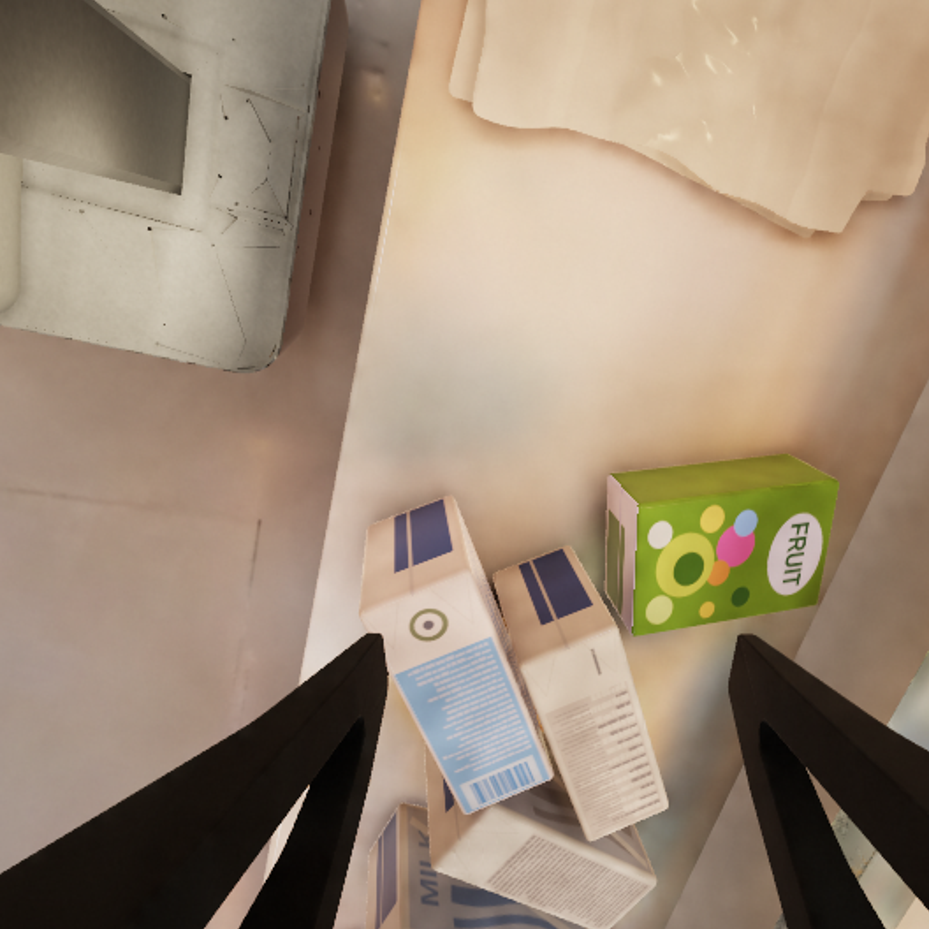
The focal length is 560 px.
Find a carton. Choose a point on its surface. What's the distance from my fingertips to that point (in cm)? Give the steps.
Where the fingertips would meet: pixel (555, 661), depth ≈ 10.9 cm
Carton: pixel (431, 595), depth ≈ 18.3 cm
Ahead = object depth − fingertip depth = 18.3 − 10.9 = 7.4 cm
Right of the fingertips ≈ -3.6 cm
Down from the fingertips ≈ 0.7 cm
Distance = √(ahead² + right² + down²) = √(7.4² + (-3.6)² + 0.7²) = 8.3 cm
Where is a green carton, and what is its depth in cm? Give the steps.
Location: (727, 516)
Edges: (605, 556), (830, 531)
Span in pixels = √((830 − 605)² + (556 − 531)²) = 226 px
Actual span ≈ 9.8 cm
Depth = focal length × actual span ÷ span in pixels = 560 × 9.8 ÷ 226 = 24.3 cm
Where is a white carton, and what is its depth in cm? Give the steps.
Location: (544, 614)
Edges: (533, 558), (636, 821)
Span in pixels = √((636 − 533)² + (821 − 558)²) = 282 px
Actual span ≈ 11.9 cm
Depth = focal length × actual span ÷ span in pixels = 560 × 11.9 ÷ 282 = 23.6 cm
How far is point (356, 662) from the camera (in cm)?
9.4
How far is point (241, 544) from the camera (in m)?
1.035
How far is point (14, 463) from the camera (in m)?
0.911
